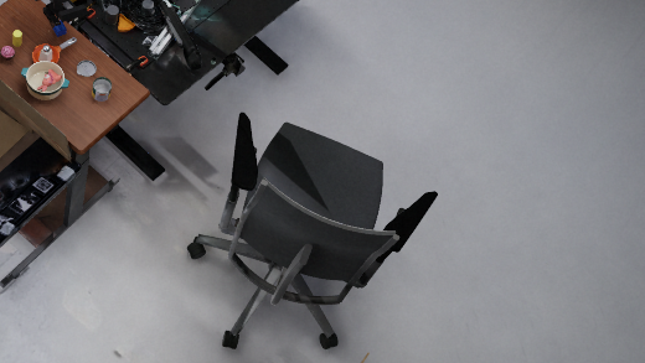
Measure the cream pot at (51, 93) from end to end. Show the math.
True span ≈ 13.6 cm
Opposite edges: (37, 61), (54, 97)
Span in the image = sqrt((54 - 37)^2 + (97 - 61)^2) = 40 px
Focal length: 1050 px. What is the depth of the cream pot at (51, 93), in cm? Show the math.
Depth = focal length * true span / span in the image = 1050 * 13.6 / 40 = 357.0 cm
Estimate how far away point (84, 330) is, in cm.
394.4
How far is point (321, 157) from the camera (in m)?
3.929
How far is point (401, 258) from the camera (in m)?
4.361
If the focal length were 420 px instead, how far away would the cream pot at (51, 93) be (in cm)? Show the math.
Depth = focal length * true span / span in the image = 420 * 13.6 / 40 = 142.8 cm
